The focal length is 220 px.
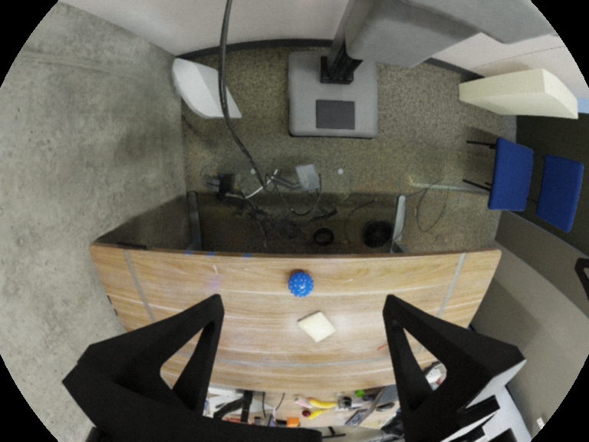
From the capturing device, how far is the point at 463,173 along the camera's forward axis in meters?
1.286

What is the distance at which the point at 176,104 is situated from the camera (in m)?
1.111

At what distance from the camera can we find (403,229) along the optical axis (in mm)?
1448

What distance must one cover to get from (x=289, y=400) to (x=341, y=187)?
127.2cm

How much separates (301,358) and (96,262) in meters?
0.835

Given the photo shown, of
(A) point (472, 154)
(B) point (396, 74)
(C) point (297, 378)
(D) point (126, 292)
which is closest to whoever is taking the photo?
(D) point (126, 292)

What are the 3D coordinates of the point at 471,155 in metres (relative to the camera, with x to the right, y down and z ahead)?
(1.307, -0.485, 1.233)

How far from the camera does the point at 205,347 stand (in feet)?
0.295

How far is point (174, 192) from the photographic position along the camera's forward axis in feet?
4.025

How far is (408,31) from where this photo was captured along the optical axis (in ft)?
0.728

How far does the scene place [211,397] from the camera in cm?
93.5

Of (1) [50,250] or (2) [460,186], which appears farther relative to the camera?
(2) [460,186]

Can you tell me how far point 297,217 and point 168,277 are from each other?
0.957 metres

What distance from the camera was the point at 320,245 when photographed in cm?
145.2

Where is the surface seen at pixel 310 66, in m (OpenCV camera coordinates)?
(0.080, -0.784, 0.940)

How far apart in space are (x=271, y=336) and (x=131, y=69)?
4.108 feet

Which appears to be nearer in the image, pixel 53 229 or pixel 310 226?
pixel 53 229
